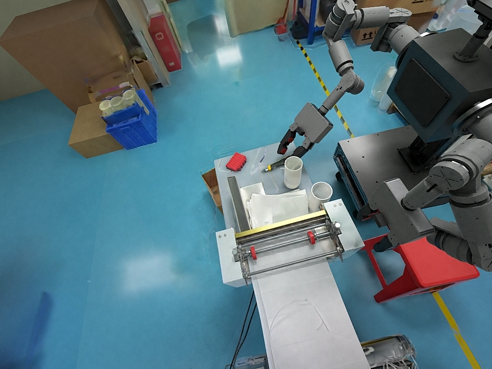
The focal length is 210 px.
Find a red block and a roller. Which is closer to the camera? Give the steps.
Red block: pixel (232, 164), depth ≈ 125.2 cm
Roller: pixel (310, 234), depth ≈ 79.8 cm
Comparison: 79.8 < 125.2
Closer: roller
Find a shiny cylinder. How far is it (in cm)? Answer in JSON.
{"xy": [383, 350], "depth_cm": 80.6}
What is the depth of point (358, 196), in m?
1.392
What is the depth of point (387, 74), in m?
1.836
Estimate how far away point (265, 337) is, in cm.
71.0
